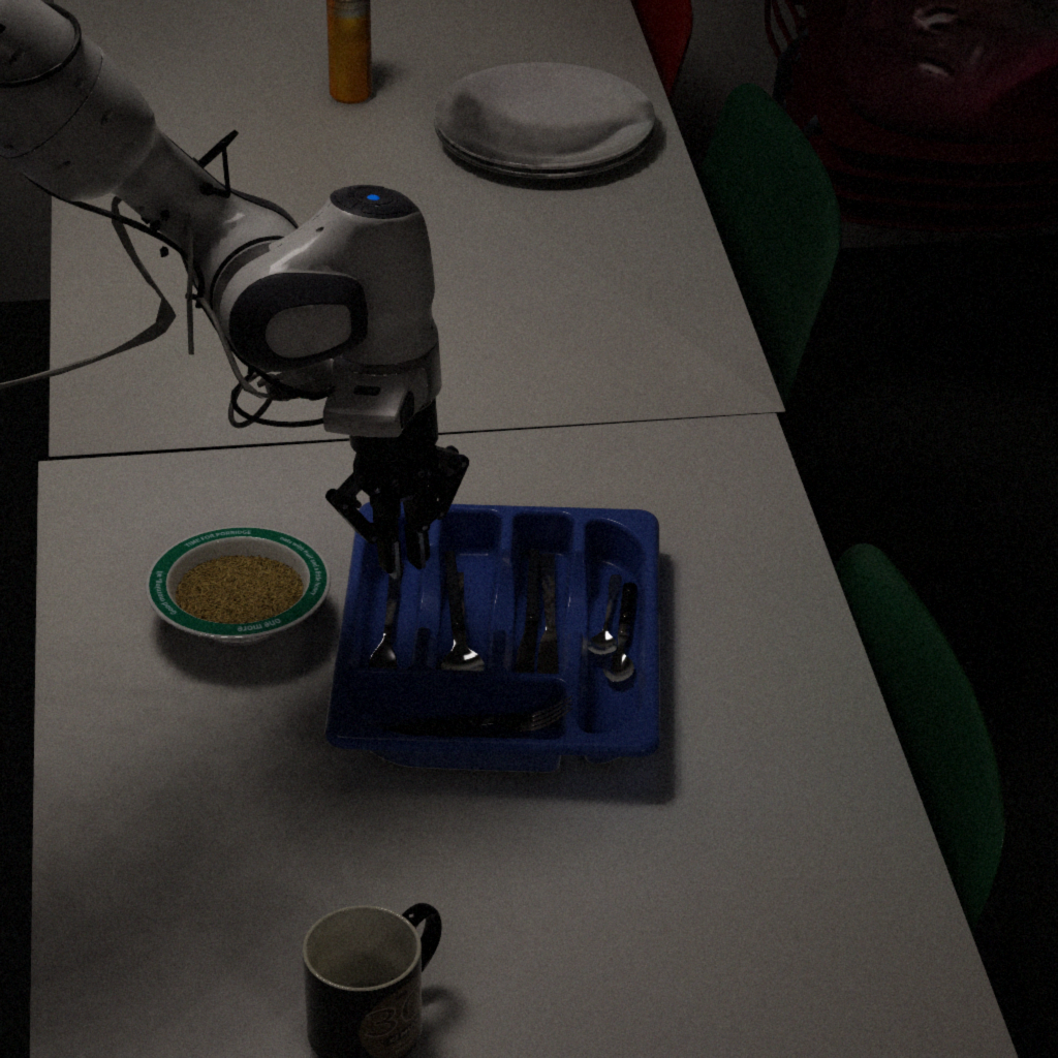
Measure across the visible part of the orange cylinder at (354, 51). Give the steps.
True span ≈ 5.3 cm
Edges: (327, 52), (371, 51)
Span in pixels = √((371 − 327)² + (52 − 51)²) = 44 px
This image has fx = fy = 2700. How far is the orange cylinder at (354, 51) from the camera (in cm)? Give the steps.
Distance from the camera = focal length × true span ÷ span in pixels = 2700 × 5.3 ÷ 44 = 325.2 cm
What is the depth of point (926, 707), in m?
2.444
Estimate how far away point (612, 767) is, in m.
2.319
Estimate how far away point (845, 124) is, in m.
3.622
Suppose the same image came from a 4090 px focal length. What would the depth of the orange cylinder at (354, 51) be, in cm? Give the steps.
Distance from the camera = focal length × true span ÷ span in pixels = 4090 × 5.3 ÷ 44 = 492.7 cm
